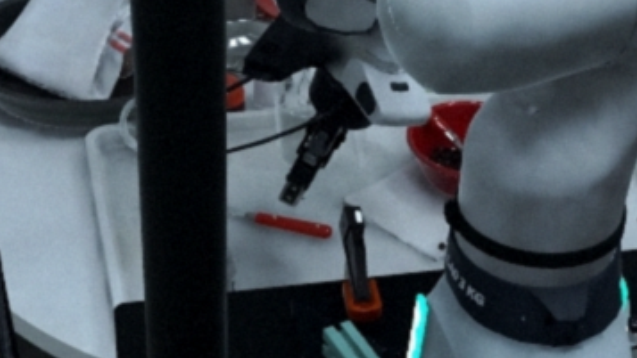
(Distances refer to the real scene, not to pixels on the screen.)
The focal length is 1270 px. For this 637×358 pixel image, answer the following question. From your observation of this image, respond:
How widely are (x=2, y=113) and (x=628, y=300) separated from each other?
88.2 cm

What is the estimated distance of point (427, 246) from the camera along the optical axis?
138.5cm

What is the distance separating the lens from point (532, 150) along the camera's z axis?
76.5 cm

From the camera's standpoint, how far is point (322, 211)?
1.44 metres

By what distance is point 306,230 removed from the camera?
54.97 inches

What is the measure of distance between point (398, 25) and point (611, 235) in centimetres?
22.3

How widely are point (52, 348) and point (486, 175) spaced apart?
2.096ft

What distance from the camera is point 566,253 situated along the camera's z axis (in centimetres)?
78.6

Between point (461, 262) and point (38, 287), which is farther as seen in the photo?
point (38, 287)

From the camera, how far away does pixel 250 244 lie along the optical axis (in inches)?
54.61

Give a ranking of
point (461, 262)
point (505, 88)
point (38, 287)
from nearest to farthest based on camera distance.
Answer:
point (505, 88) → point (461, 262) → point (38, 287)

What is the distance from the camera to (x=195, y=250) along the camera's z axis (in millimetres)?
415

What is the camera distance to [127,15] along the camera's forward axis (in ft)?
5.30

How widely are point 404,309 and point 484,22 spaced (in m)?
0.43

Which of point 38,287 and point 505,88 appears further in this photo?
point 38,287

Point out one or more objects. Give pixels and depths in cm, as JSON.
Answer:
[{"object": "red handled knife", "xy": [295, 227], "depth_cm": 140.0}]

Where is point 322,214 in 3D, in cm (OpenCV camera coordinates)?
(0.5, 4.0, 143.5)

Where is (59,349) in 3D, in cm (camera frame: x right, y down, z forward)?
(-24.9, 16.5, 127.6)
